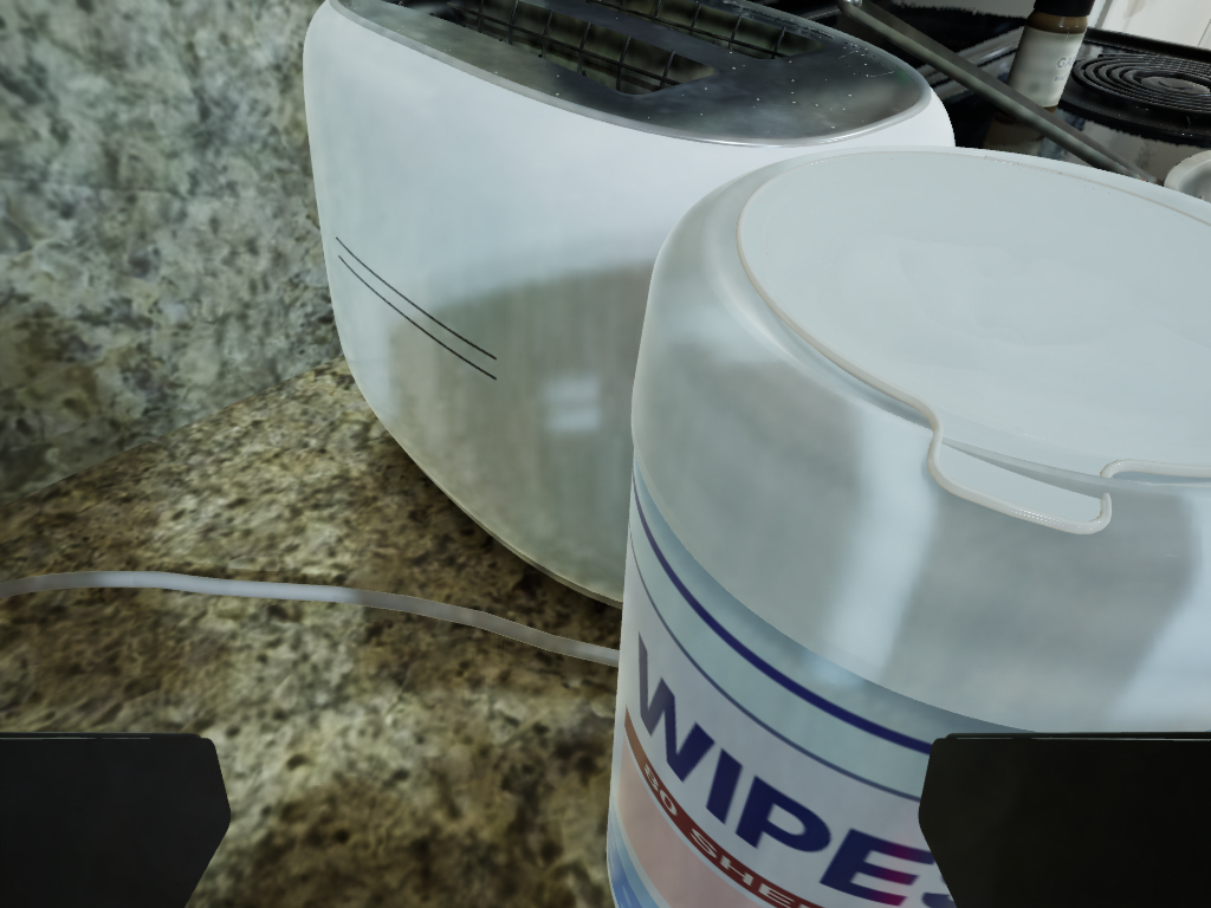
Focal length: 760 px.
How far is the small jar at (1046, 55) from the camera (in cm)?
59.0
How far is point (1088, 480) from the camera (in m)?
0.073
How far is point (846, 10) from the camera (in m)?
0.440
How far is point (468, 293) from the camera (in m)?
0.249
